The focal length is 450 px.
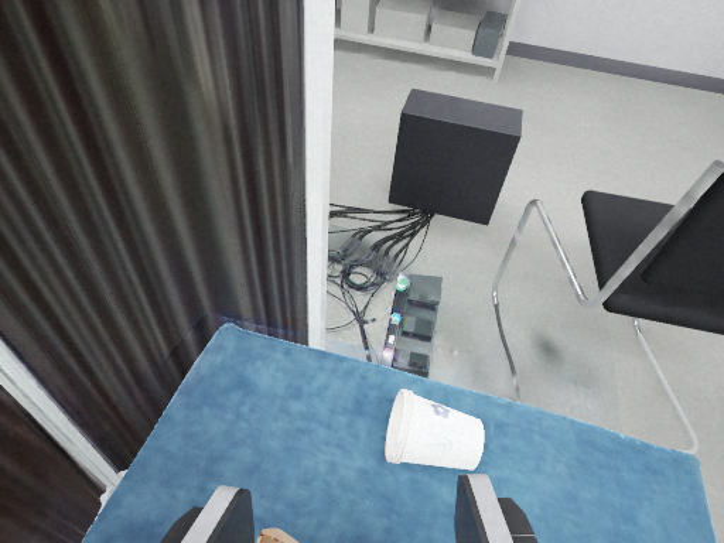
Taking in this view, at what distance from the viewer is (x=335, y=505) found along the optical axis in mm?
452

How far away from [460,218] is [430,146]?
1.149 ft

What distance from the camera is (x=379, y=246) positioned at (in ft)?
5.586

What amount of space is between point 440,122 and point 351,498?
4.608ft

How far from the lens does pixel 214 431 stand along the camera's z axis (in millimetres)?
493

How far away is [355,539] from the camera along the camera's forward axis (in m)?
0.433

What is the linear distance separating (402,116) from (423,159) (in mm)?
185

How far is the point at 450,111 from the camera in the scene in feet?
5.383

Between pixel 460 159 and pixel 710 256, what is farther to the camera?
pixel 460 159

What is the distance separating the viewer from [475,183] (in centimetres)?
173.8

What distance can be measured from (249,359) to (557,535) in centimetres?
38.3

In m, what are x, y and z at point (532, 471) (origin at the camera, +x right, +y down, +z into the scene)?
(0.185, 0.217, 0.489)

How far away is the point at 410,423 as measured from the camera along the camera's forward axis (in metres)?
0.440

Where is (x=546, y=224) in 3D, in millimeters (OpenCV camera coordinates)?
(493, -127, 1205)

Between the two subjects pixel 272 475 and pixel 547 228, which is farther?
pixel 547 228

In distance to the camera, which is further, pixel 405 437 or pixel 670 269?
pixel 670 269

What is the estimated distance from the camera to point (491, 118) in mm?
1627
